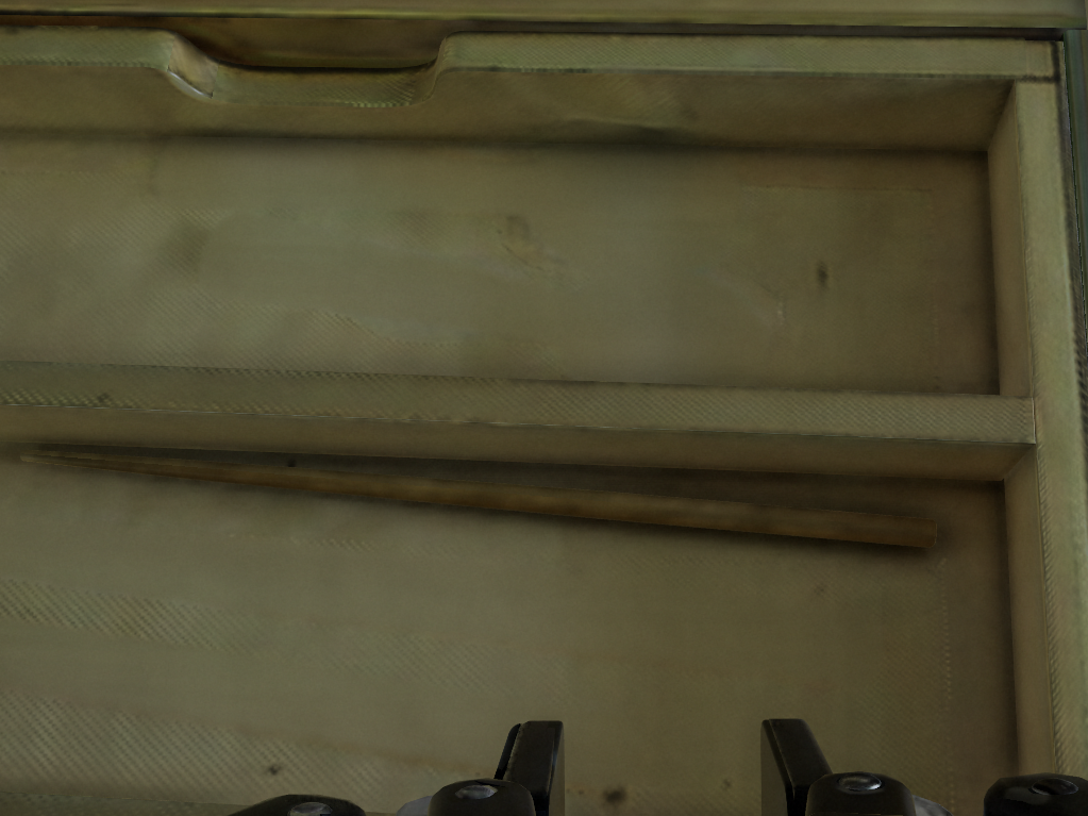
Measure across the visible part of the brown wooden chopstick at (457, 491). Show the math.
Real span ≈ 23.0 cm
Edge pixels: (20, 454), (936, 533)
Span in pixels = sqrt((936 - 20)^2 + (533 - 454)^2) = 919 px
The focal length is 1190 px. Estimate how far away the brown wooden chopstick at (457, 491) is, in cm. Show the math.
Depth = focal length * real span / span in pixels = 1190 * 23.0 / 919 = 29.8 cm
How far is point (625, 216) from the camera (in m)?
0.33
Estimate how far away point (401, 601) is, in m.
0.29
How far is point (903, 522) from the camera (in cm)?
28.3
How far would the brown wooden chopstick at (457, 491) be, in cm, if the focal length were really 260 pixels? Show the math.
Depth = focal length * real span / span in pixels = 260 * 23.0 / 919 = 6.5 cm
